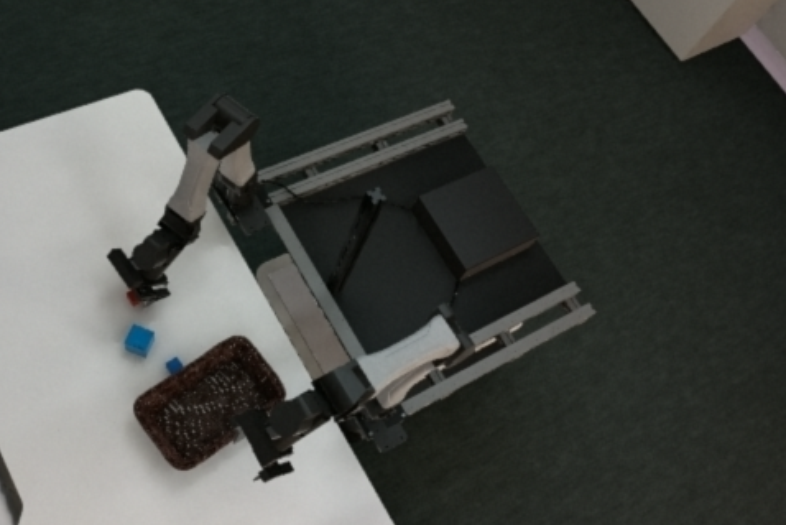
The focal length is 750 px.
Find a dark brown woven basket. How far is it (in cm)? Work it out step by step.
Location: (242, 364)
Opposite edges: (153, 442), (264, 360)
Apparent span = √((264 - 153)² + (442 - 360)²) = 138 px
Real span ≈ 30.1 cm
Depth = focal length × real span / apparent span = 750 × 30.1 / 138 = 163.6 cm
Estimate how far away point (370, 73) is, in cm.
310.1
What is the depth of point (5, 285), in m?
1.701
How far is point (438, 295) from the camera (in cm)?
186.5
